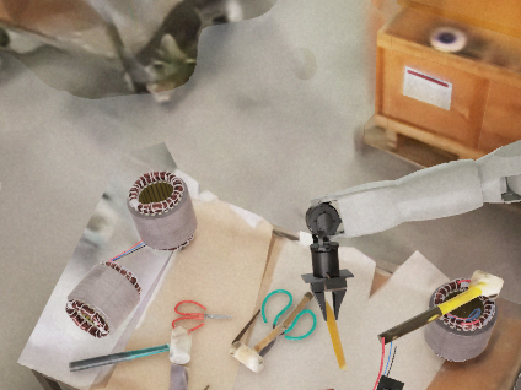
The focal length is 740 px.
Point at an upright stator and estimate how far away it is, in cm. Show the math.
Location: (164, 204)
Opposite edges: (147, 172), (178, 248)
Size in pixels = √((178 − 147)² + (248 − 172)²) = 82 px
Real size ≈ 21.7 cm
Distance from the camera = focal length × real size ÷ size in pixels = 740 × 21.7 ÷ 82 = 195.8 cm
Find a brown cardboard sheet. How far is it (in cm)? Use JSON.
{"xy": [216, 274], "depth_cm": 191.8}
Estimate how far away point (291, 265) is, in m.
1.906
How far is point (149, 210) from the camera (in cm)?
184.7
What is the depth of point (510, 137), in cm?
276.8
